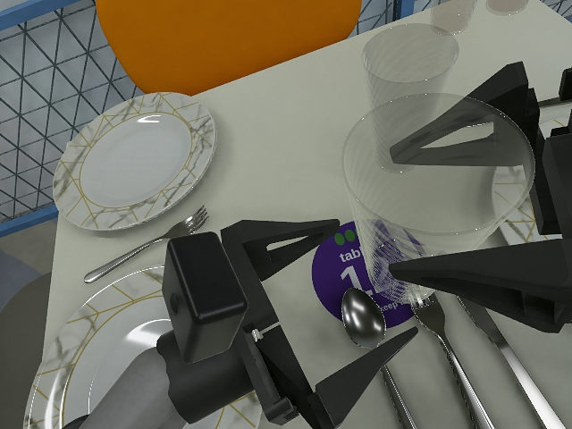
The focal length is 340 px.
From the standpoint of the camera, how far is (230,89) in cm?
57.2

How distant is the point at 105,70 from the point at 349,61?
99.3cm

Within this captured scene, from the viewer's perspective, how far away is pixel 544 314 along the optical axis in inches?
6.15

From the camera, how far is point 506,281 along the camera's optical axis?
0.138 metres

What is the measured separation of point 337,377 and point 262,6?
0.936 m

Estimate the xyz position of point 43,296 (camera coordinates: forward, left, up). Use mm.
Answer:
(726, 513, -173)

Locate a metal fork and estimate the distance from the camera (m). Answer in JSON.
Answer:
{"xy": [436, 323], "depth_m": 0.322}

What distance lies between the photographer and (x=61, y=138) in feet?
4.430

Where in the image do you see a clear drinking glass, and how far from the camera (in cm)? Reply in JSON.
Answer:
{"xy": [416, 197], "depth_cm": 24.8}

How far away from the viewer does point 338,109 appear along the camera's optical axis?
0.499 metres

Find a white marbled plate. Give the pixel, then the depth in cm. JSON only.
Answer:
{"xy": [118, 145], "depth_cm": 54.1}

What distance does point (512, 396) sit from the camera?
0.957 feet

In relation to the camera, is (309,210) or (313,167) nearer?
(309,210)

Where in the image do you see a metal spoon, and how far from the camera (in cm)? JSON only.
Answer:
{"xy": [360, 325], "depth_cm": 33.6}

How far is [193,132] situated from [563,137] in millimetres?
449

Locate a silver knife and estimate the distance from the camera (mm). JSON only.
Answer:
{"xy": [523, 377], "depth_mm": 291}

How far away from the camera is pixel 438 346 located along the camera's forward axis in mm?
322

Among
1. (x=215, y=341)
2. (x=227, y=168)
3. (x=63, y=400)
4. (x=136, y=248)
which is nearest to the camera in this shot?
(x=215, y=341)

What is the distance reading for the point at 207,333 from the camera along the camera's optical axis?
133 millimetres

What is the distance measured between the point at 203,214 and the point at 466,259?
0.358 m

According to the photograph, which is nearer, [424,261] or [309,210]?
[424,261]

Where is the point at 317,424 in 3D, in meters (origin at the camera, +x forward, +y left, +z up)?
(0.208, -0.019, -0.127)
